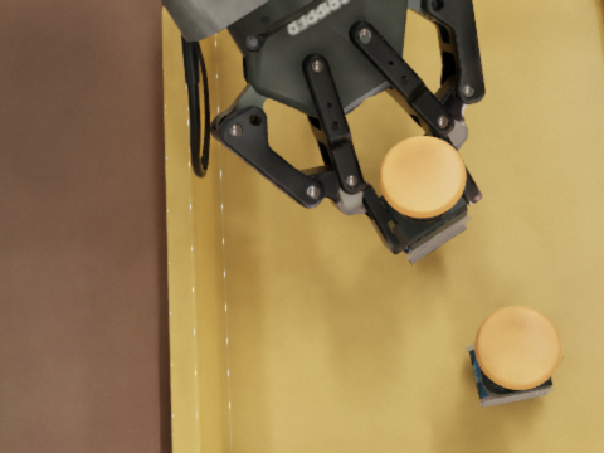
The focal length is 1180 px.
Q1. From the camera's point of view, which is nearer: the orange button at <417, 193> or the point at <537, 198>? Answer in a sentence.
A1. The orange button at <417, 193> is closer to the camera.

Q2. Between the point at <336, 69> and the point at <101, 154>, which is at greater depth? Answer in a sentence.
A2. The point at <101, 154> is further away.

Q3. Can you tell how far the point at <394, 410> is from the camera? Tell me briefly.
A3. Close to 60.4 cm.

Q4. How far back from the lens is the point at <38, 271>? Answer in a sentence.
A4. That's 64.8 cm.

Q5. The point at <345, 344> is how far from the camera? Answer in a sentence.
A5. That's 61.6 cm.

Q6. what depth is the point at <576, 39> at
Tell me briefly.
A6. Approximately 65.1 cm.

